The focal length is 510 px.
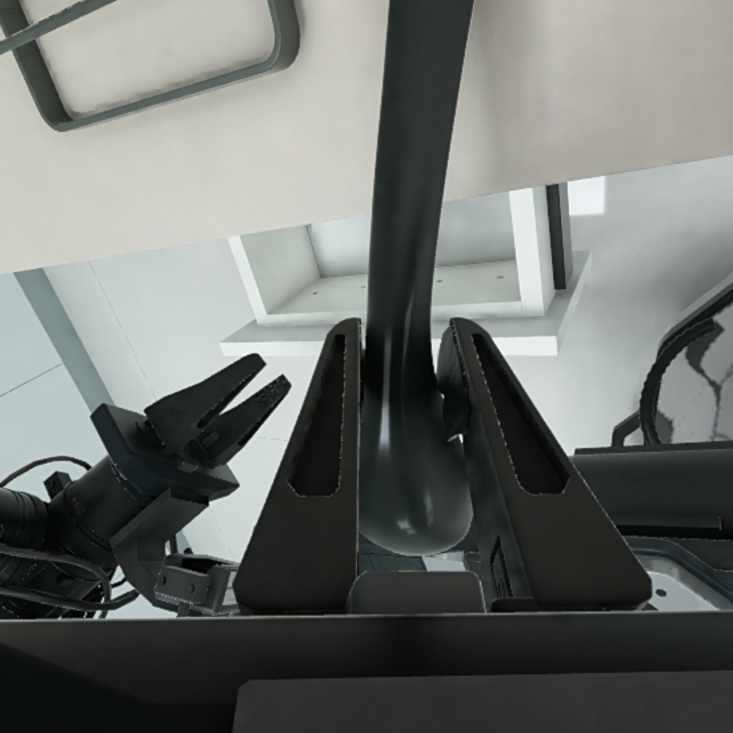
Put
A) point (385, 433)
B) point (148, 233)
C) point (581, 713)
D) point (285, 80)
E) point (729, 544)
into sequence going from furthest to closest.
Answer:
point (729, 544) → point (148, 233) → point (285, 80) → point (385, 433) → point (581, 713)

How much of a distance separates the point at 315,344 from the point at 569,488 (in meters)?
0.46

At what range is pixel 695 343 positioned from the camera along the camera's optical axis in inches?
28.12

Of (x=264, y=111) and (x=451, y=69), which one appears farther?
(x=264, y=111)

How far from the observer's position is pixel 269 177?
168 millimetres

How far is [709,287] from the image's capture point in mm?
834

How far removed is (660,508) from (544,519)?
0.41 m

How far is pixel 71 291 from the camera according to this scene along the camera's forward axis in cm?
166.4

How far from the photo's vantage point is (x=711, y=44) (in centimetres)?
10.5

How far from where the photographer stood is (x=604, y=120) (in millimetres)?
119

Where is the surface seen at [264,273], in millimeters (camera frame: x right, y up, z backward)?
(-117, 106, -592)

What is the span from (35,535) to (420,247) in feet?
0.95

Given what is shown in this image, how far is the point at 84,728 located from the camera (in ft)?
0.16

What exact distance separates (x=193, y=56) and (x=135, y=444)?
0.652 feet

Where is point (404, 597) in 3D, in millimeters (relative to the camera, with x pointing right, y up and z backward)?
(4, -27, -60)

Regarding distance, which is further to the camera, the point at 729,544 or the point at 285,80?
the point at 729,544

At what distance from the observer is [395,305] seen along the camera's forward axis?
4.29 inches

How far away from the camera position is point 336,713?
0.129 feet

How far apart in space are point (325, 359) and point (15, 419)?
5.919ft

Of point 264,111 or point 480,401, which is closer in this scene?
point 480,401

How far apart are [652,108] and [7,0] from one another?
20.4 centimetres

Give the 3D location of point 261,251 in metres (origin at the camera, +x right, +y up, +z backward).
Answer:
(-0.119, 0.131, -0.588)

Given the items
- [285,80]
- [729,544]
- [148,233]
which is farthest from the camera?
[729,544]
